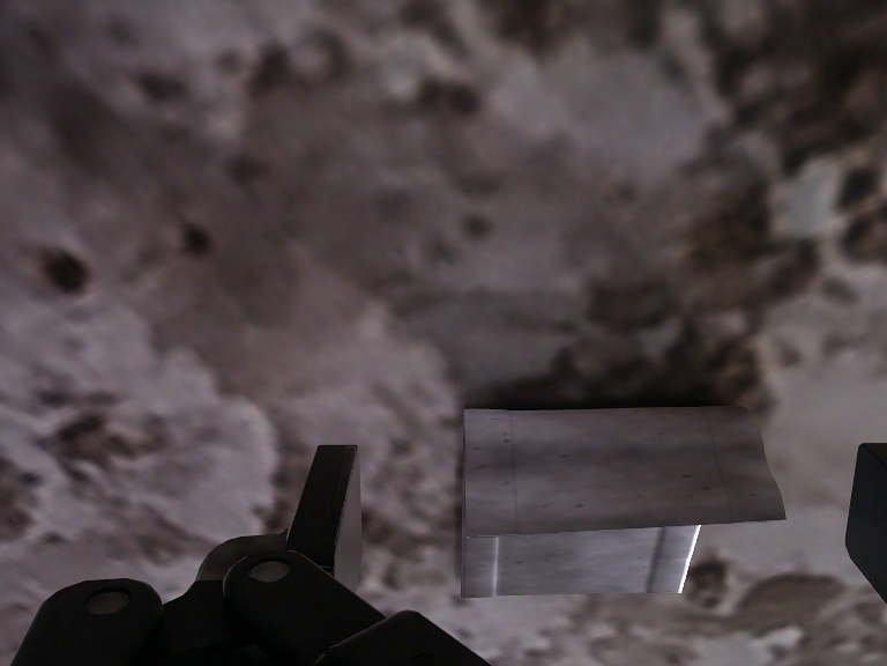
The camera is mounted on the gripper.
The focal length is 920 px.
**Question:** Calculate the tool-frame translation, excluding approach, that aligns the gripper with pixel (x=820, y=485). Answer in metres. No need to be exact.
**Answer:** right by 0.05 metres, down by 0.02 metres

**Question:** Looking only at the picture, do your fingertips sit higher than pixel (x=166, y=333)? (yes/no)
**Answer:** no

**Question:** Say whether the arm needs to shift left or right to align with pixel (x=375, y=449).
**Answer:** left

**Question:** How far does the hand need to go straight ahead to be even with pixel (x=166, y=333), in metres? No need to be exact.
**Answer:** 0.01 metres

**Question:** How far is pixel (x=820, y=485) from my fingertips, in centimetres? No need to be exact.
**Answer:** 6 centimetres

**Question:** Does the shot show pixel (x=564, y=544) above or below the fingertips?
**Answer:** below

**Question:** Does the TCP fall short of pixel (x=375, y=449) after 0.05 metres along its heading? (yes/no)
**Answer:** no

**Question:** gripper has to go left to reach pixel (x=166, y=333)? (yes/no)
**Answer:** yes

